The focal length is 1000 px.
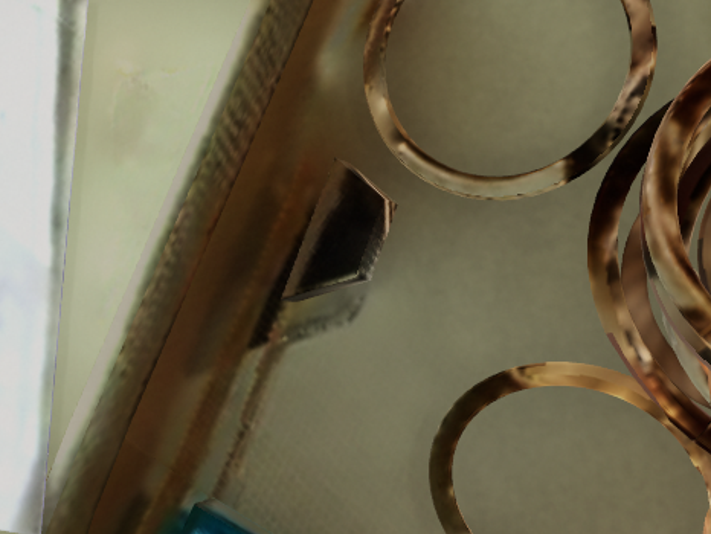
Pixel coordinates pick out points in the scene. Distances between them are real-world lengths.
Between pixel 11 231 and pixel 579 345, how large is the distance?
0.120 metres

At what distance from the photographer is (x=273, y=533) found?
0.761 feet

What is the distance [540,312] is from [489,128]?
4.1 centimetres

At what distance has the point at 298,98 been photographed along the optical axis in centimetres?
23.5

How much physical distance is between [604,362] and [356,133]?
74mm

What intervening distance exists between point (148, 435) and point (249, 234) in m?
0.056

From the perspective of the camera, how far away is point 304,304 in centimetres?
23.2

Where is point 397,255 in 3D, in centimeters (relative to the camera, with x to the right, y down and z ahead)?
(0.9, -0.3, 22.5)

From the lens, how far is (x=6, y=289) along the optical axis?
0.471 ft

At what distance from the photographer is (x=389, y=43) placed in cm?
22.8

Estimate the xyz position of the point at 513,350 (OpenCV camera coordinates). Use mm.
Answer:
(33, 17, 216)

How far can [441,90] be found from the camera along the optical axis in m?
0.224

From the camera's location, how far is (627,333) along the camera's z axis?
164mm

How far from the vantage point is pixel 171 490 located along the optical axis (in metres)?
0.238

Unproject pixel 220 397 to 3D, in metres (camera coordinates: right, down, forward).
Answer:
(-0.032, 0.031, 0.238)

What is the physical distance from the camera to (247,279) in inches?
9.34
